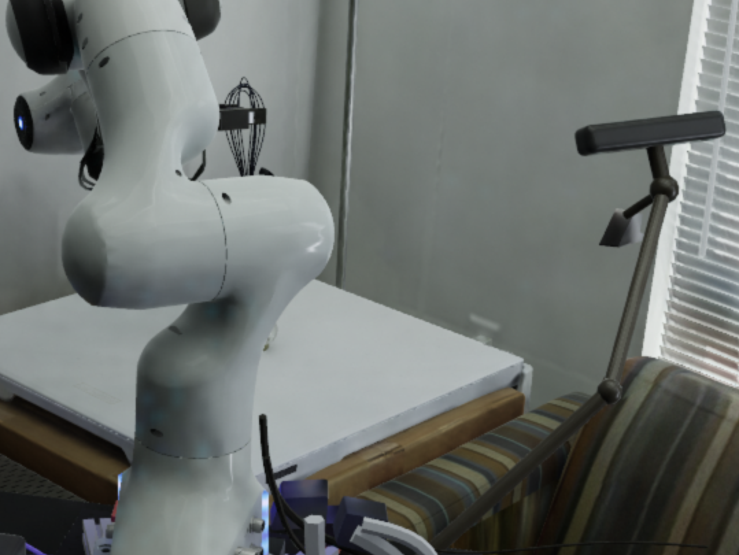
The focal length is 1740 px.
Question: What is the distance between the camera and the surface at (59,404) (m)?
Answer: 2.29 m

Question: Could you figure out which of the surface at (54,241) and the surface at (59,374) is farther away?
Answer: The surface at (54,241)

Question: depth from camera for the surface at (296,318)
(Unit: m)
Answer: 2.61 m

